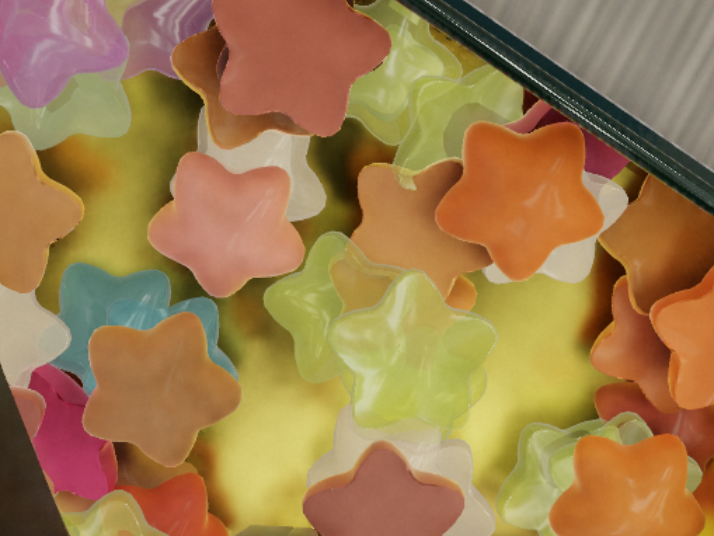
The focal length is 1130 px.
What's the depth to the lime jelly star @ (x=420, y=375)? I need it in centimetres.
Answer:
13.7 centimetres
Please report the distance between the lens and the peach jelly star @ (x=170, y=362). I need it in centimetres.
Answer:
13.7 centimetres
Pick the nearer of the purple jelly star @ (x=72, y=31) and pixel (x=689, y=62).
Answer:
the purple jelly star @ (x=72, y=31)
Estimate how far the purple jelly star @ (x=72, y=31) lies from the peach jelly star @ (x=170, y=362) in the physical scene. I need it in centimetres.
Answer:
4.1 centimetres
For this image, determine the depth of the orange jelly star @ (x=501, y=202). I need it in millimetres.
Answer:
131 millimetres
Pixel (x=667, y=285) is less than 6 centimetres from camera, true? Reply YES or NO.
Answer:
NO
